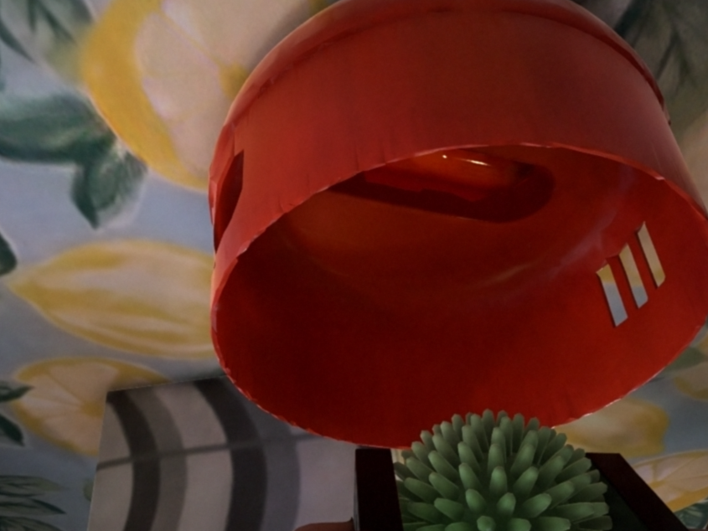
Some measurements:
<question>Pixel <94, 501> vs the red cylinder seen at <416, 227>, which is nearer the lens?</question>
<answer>The red cylinder seen at <416, 227></answer>
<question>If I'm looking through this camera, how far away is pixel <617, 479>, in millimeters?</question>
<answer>150 millimeters</answer>
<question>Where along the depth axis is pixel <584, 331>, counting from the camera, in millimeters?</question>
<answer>242 millimeters</answer>
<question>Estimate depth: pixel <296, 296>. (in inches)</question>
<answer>9.9 inches</answer>
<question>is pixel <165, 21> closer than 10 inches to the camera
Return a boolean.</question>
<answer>True</answer>
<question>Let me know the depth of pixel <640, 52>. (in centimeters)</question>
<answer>22.4 centimeters</answer>
